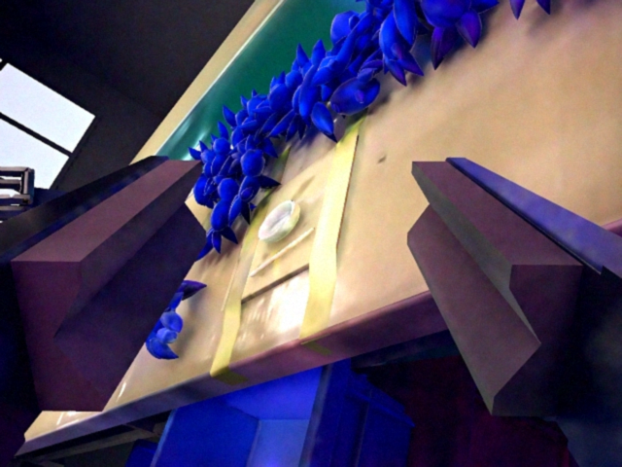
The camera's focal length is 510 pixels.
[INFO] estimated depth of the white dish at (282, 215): 39.9 centimeters
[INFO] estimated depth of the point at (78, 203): 7.4 centimeters
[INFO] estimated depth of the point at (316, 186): 38.4 centimeters
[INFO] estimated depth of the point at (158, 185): 8.9 centimeters
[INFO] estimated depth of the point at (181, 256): 9.9 centimeters
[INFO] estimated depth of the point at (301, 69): 44.8 centimeters
